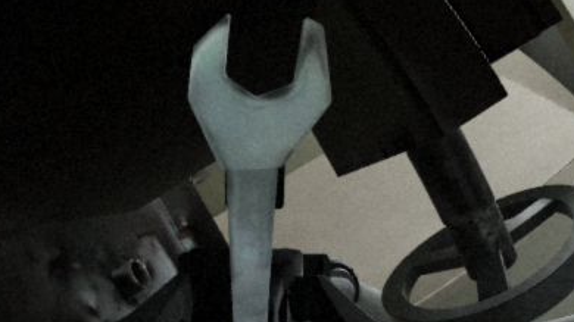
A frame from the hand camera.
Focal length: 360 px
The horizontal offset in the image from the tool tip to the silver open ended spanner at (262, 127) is 0.4 cm right.
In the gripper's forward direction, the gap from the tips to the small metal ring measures 11.6 cm.
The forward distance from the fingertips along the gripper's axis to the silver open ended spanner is 1.8 cm.
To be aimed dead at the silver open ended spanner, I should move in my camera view up.
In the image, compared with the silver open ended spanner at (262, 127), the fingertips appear lower.
